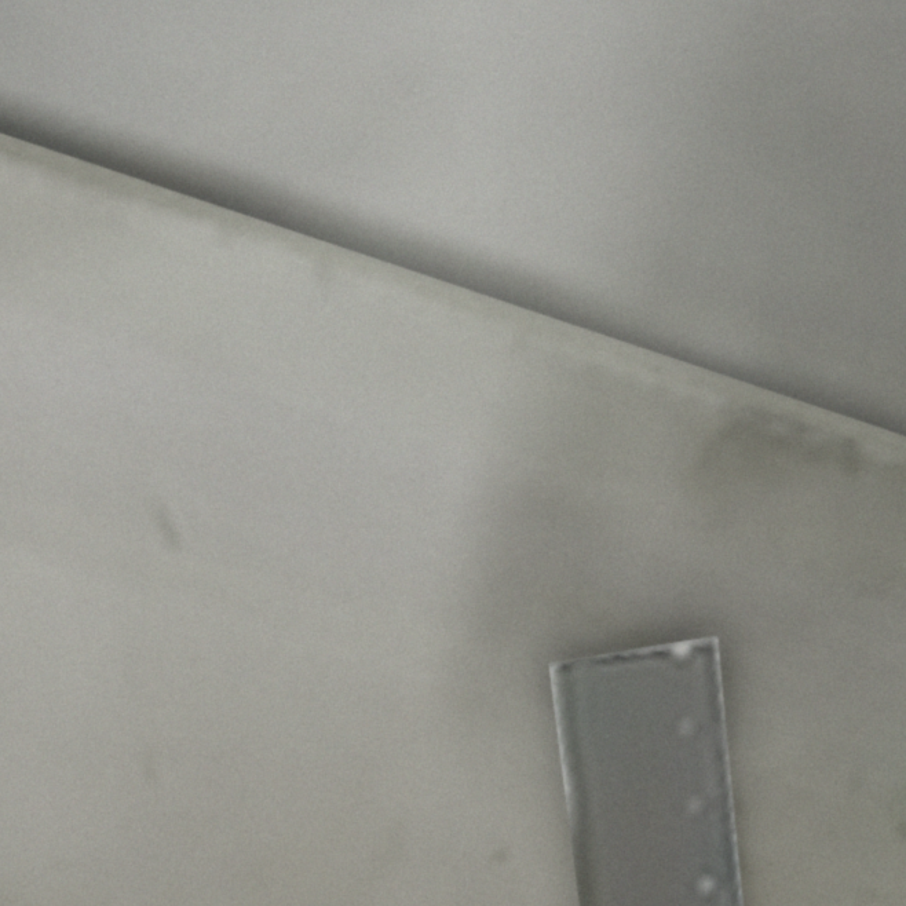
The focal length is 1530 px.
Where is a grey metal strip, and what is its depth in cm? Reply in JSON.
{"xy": [673, 864], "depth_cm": 13.7}
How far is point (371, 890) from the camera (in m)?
0.139
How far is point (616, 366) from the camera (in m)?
0.128
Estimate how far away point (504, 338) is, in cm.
12.7
